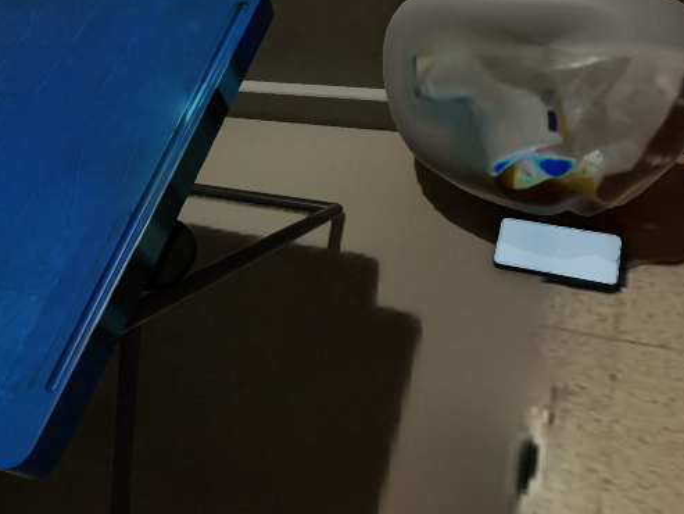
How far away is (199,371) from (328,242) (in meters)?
0.26

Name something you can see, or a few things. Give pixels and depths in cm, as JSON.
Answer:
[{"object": "phone", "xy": [580, 246], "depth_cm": 83.2}, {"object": "translucent grey bag", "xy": [518, 122], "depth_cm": 68.9}]

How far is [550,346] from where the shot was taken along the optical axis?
78.9 cm

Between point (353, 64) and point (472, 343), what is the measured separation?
0.45m

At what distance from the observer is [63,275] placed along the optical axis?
370 millimetres

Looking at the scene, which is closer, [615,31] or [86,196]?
[86,196]

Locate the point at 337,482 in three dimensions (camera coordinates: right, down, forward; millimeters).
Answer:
(-6, 266, 760)

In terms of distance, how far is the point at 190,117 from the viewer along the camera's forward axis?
0.42m

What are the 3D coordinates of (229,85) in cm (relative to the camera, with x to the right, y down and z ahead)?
(-8.2, -12.6, 43.8)

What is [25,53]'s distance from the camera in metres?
0.49

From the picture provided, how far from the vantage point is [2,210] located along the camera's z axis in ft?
1.34

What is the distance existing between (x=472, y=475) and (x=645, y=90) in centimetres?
46.3

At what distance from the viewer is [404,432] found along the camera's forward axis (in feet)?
2.54

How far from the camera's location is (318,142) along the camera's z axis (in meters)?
1.02

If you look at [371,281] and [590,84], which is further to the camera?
[371,281]

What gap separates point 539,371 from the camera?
2.549 feet

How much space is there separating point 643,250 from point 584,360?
0.18 metres

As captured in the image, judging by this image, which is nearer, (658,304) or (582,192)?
(582,192)
